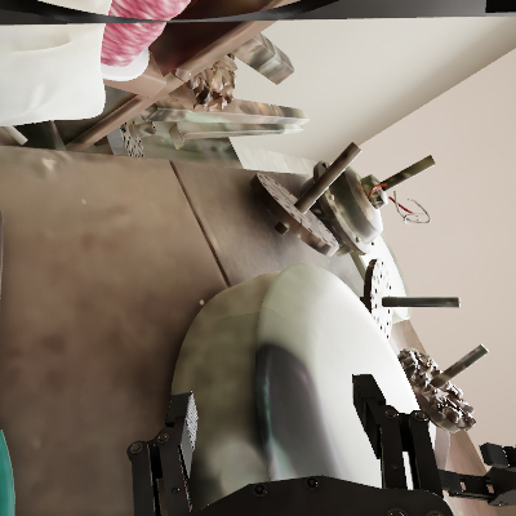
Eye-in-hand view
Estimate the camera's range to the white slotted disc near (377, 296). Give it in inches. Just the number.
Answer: 22.1
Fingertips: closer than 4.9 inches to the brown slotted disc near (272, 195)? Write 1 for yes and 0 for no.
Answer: 0
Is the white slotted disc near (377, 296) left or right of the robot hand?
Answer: right
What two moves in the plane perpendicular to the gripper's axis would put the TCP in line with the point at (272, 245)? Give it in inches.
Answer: right: 1.1 / down: 1.2
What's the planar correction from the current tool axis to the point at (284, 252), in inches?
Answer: right: 1.7 / down: 1.8
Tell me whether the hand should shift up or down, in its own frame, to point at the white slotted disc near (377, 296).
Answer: down
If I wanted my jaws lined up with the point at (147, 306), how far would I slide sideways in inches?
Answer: left: 3.1
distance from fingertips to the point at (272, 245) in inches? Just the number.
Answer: 11.4
